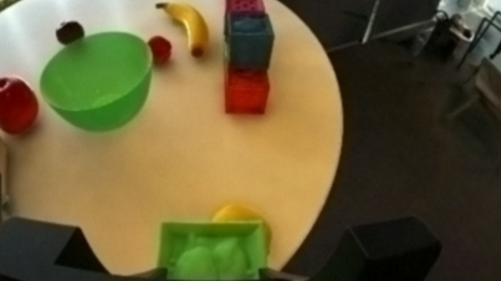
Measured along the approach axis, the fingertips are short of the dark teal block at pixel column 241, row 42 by 245 mm.
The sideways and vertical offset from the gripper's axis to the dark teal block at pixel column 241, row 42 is 36 mm right and 97 mm up.
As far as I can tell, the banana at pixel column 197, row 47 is 452 mm from the camera.
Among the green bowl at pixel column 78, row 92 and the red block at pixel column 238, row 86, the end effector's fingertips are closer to the red block.
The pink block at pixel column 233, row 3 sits 353 mm from the gripper's fingertips.
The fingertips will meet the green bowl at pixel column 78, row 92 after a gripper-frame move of 198 mm left, 26 mm up and 277 mm forward.
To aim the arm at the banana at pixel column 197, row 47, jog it 24 mm left and 78 mm up.
